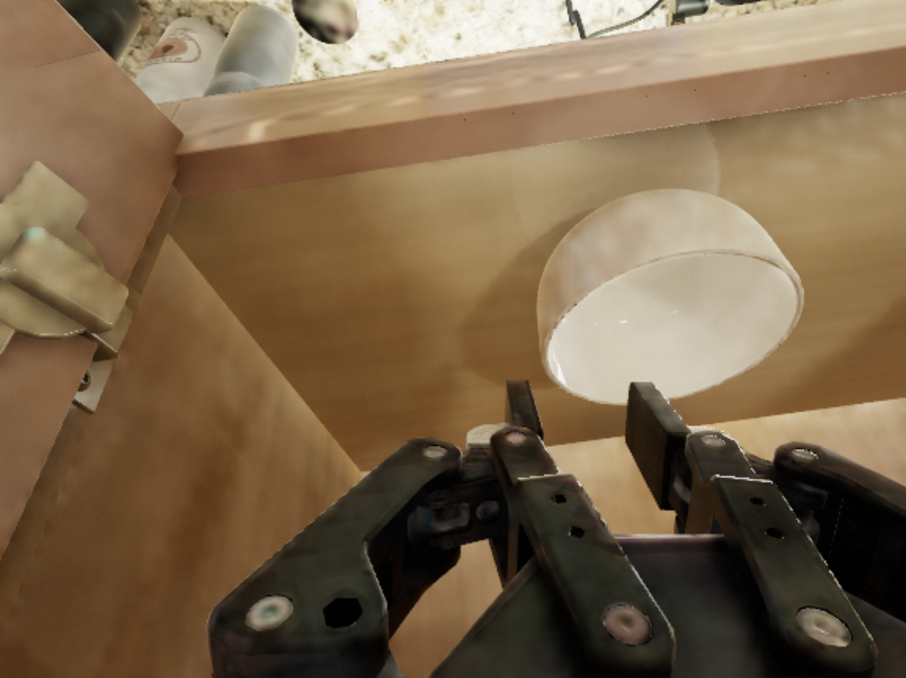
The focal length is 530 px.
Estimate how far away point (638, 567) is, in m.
0.09
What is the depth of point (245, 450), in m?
0.26
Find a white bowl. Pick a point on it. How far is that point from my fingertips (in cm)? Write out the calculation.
Where the fingertips would meet: pixel (577, 408), depth ≈ 16.9 cm
White bowl: pixel (687, 268), depth ≈ 26.2 cm
Ahead = object depth − fingertip depth = 26.2 − 16.9 = 9.3 cm
Right of the fingertips ≈ 6.8 cm
Down from the fingertips ≈ -5.4 cm
Distance = √(ahead² + right² + down²) = √(9.3² + 6.8² + (-5.4)²) = 12.7 cm
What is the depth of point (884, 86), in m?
0.20
